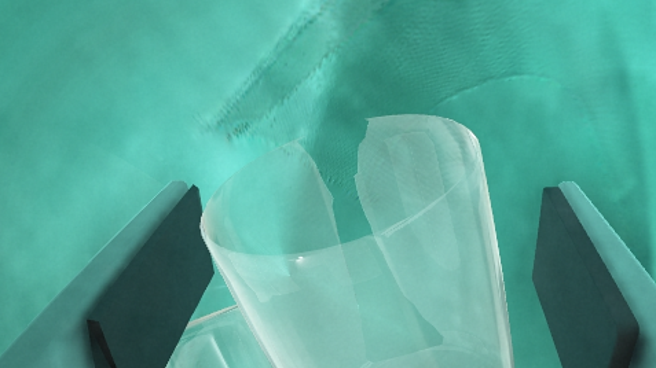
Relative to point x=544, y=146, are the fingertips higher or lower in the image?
lower
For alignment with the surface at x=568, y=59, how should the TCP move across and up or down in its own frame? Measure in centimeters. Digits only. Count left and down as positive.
-3.9, -3.3
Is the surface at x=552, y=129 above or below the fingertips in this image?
above
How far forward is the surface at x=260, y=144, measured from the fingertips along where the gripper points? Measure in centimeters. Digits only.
2.3
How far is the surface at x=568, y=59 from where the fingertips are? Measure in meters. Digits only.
0.052
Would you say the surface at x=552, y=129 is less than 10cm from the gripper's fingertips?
yes
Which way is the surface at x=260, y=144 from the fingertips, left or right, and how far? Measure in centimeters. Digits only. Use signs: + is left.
2.7
